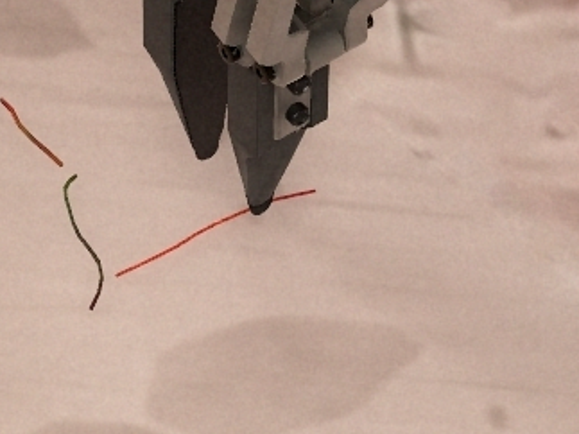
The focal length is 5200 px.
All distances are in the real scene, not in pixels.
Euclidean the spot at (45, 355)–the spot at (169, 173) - 0.06 m
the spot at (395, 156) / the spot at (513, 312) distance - 0.05 m
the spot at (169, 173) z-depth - 1.22 m
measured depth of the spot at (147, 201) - 1.21 m
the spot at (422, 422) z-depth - 1.17 m
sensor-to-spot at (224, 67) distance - 1.19 m
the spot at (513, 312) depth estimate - 1.19 m
